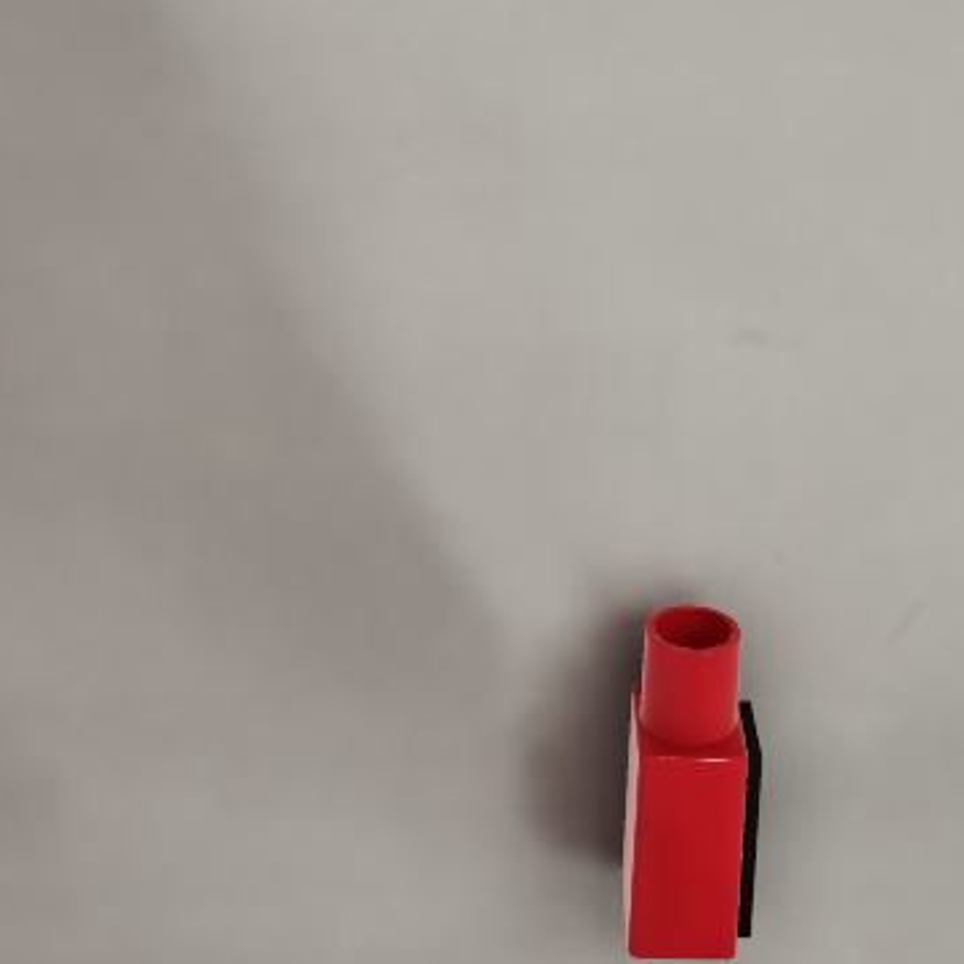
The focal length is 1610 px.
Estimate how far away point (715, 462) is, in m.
0.157
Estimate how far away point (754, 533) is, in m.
0.159
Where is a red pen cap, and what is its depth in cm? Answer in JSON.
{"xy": [677, 712], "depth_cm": 15.2}
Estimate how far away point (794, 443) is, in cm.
15.6
